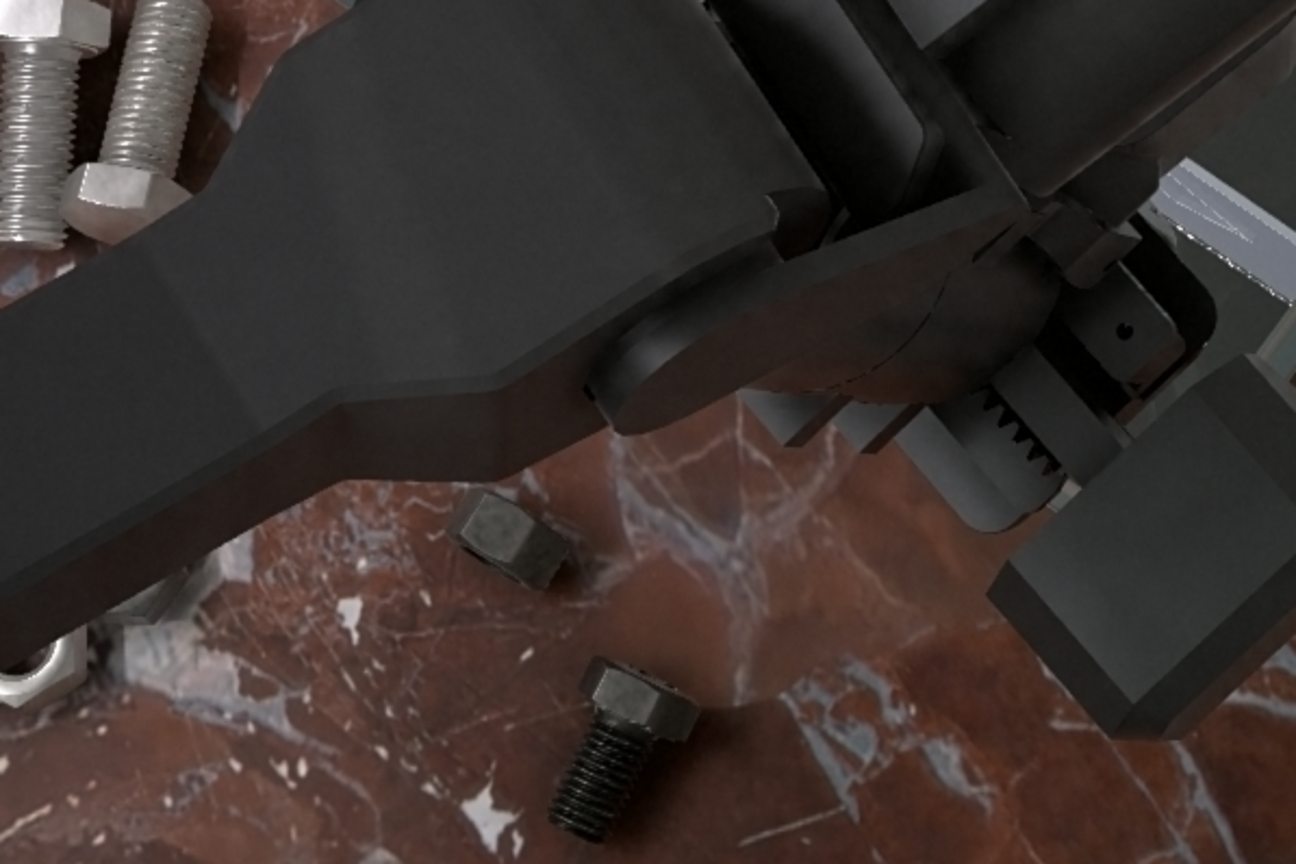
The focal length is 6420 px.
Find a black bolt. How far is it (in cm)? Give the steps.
Pixel: (611, 760)
Endpoints: (571, 833), (650, 675)
Size in the image = sqrt((650 - 571)^2 + (833 - 675)^2) = 177 px
Actual size: about 3.4 cm
Depth = focal length * actual size / size in the image = 6420 * 3.4 / 177 = 123.3 cm
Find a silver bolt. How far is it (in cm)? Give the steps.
Pixel: (153, 79)
Endpoints: (107, 242), (203, 3)
Size in the image = sqrt((203 - 107)^2 + (242 - 3)^2) = 258 px
Actual size: about 5.2 cm
Depth = focal length * actual size / size in the image = 6420 * 5.2 / 258 = 129.4 cm
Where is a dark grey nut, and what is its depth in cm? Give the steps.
Pixel: (483, 535)
Endpoints: (458, 508), (555, 569)
Size in the image = sqrt((555 - 458)^2 + (569 - 508)^2) = 115 px
Actual size: about 2.2 cm
Depth = focal length * actual size / size in the image = 6420 * 2.2 / 115 = 122.8 cm
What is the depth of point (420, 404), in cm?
93.0
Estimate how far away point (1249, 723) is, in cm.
123.3
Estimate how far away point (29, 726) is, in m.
1.261
